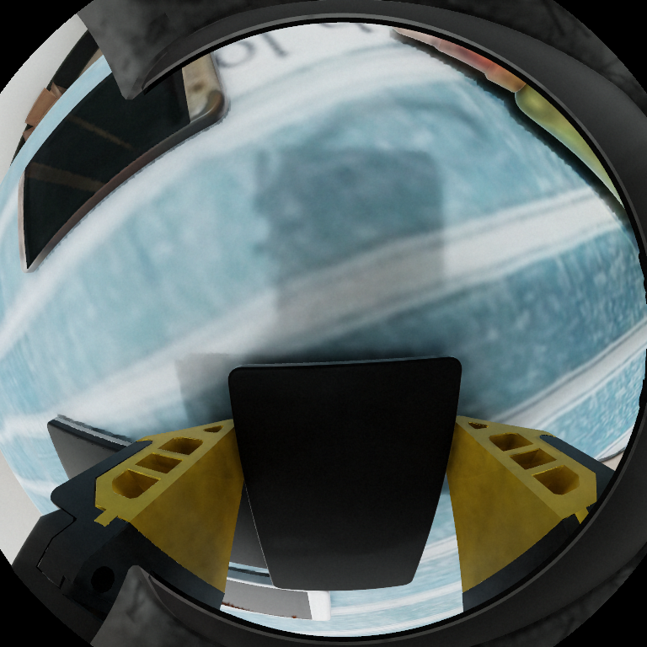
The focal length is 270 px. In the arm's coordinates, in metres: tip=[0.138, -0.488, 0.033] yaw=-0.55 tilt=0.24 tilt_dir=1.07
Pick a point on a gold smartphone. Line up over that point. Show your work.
Gold smartphone: at (56, 170)
Where the gripper would land: (346, 429)
Error right in the picture ≈ -0.136 m
Error up in the picture ≈ 0.123 m
Picture right, in the arm's axes = (cos(yaw), sin(yaw)) = (cos(-0.55), sin(-0.55)) = (0.853, -0.523)
Picture up, in the arm's axes = (-sin(yaw), cos(yaw)) = (0.523, 0.853)
Move = error right × picture right + error up × picture up = -0.136 × (0.853, -0.523) + 0.123 × (0.523, 0.853) = (-0.052, 0.176) m
New position = tip + move = (0.138, -0.488) + (-0.052, 0.176) = (0.086, -0.312) m
Length of the move = √((-0.052)² + 0.176²) = 0.184 m
Lined up to begin with (within 0.02 m)? 0.184 ≥ 0.02, so no
